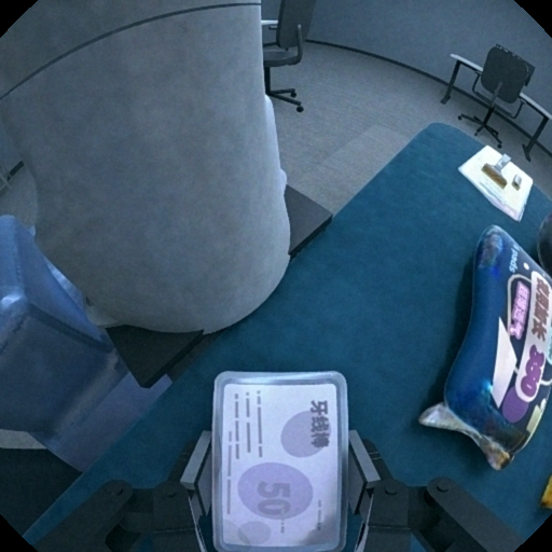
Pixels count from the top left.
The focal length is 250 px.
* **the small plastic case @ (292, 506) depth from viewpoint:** 7.2 cm
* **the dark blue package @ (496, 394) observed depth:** 8.6 cm
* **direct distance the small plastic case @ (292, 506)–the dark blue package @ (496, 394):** 11.5 cm
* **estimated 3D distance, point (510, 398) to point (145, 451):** 20.8 cm
